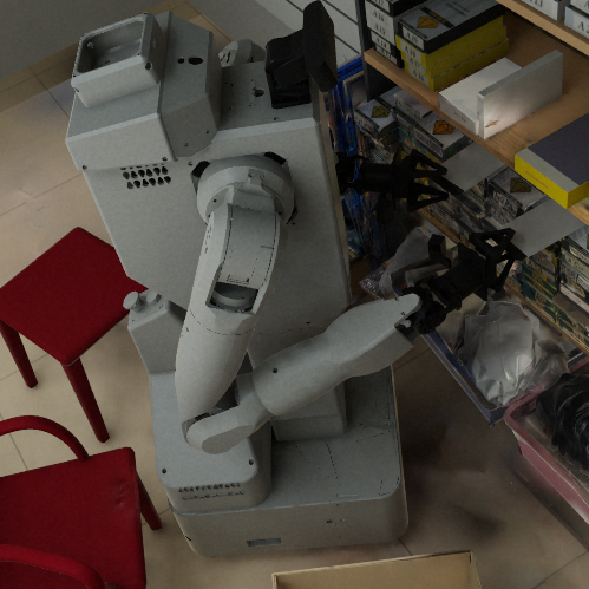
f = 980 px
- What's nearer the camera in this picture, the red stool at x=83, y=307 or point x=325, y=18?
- point x=325, y=18
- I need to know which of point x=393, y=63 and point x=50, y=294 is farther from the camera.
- point x=50, y=294
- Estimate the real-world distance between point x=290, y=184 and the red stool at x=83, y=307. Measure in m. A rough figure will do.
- 1.0 meters
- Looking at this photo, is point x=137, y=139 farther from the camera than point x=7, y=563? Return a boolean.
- false
